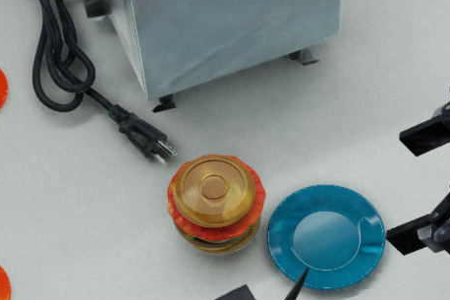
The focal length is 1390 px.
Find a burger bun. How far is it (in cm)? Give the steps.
Location: (208, 182)
Opposite edges: (172, 190), (255, 190)
Apparent size = 255 - 172 = 83 px
True size ≈ 6.5 cm
Distance = focal length * true size / apparent size = 1390 * 6.5 / 83 = 108.9 cm
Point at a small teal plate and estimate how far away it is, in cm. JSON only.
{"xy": [313, 230], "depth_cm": 115.9}
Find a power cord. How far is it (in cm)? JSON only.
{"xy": [146, 145], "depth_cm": 117.4}
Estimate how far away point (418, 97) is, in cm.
123.2
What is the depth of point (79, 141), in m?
1.20
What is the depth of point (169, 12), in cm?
109.3
